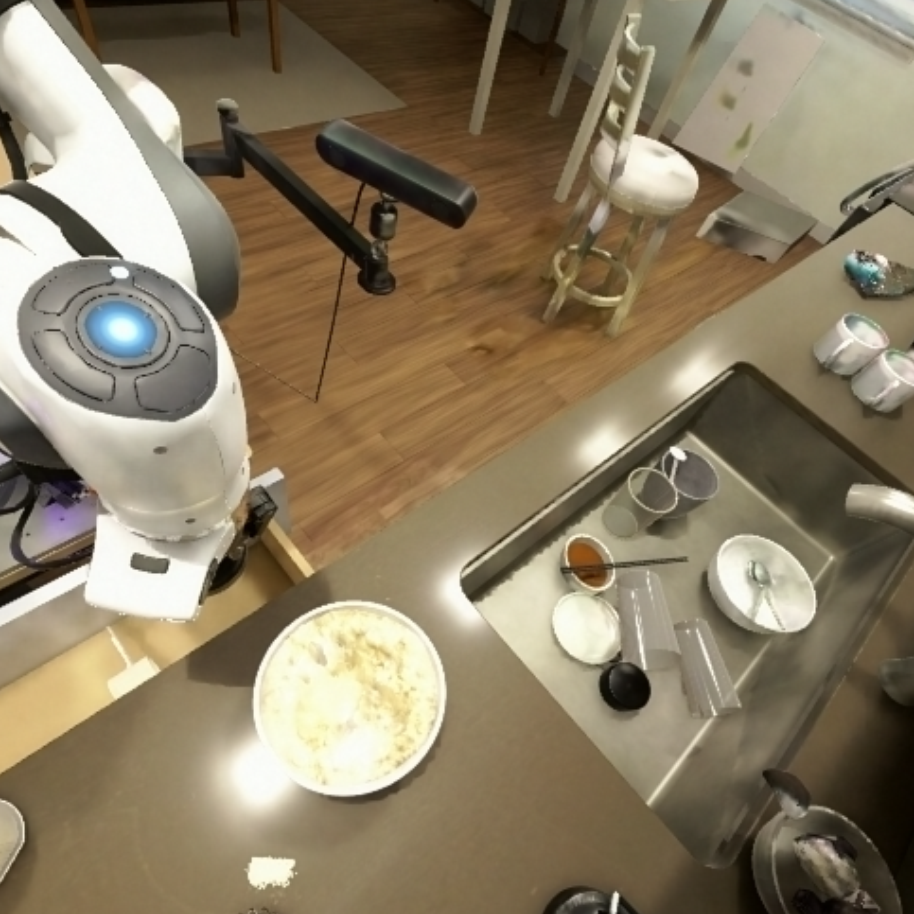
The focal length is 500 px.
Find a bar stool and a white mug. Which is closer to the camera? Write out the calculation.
Bar stool: pixel (638, 61), depth ≈ 153.1 cm
White mug: pixel (890, 392), depth ≈ 83.5 cm
Comparison: 83.5 < 153.1
Closer to the camera: white mug
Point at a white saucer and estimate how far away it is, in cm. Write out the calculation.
Location: (583, 632)
Endpoints: (586, 594), (586, 661)
Span in pixels = 661 − 594 = 67 px
Physical span ≈ 10.9 cm
Distance from the camera = focal length × physical span ÷ span in pixels = 500 × 10.9 ÷ 67 = 81.3 cm
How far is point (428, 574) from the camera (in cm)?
57.8
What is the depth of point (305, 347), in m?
1.974
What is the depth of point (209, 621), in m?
0.674
